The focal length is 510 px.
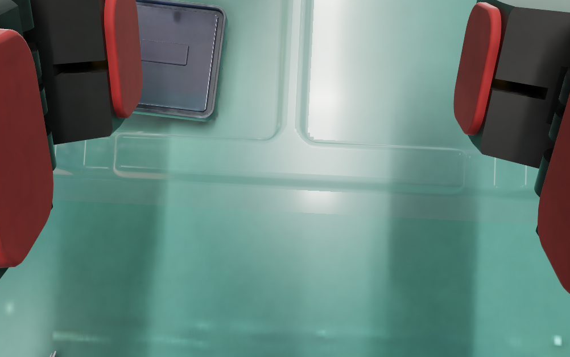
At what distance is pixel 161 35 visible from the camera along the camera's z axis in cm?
23.4

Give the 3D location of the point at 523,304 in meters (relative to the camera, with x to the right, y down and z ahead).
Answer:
(0.109, 0.058, 0.235)

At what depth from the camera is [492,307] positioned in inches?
9.27

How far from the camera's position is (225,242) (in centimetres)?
23.8

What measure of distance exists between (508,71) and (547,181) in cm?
4.4

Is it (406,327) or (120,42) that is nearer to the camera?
(120,42)

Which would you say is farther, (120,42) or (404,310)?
(404,310)

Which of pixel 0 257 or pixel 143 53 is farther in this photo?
pixel 143 53

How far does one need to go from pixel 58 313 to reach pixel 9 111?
0.187 metres

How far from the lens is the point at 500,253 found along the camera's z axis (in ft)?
0.777

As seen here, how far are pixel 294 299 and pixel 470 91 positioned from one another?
132 millimetres

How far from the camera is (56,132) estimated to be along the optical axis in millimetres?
130

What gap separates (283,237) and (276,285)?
0.023m

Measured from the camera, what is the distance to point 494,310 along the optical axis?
0.235m

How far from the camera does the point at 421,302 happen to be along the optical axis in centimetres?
23.6

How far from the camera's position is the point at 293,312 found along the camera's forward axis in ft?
0.775

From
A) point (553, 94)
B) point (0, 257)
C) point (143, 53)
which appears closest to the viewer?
point (0, 257)

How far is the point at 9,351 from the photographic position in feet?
0.776

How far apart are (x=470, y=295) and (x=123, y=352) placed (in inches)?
6.36

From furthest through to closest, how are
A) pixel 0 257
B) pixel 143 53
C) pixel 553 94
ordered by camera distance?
pixel 143 53 > pixel 553 94 > pixel 0 257

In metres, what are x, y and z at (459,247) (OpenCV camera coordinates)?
(0.080, 0.032, 0.237)

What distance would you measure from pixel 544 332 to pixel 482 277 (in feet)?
0.123

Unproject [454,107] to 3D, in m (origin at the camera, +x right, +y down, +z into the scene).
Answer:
(0.053, -0.022, 0.161)
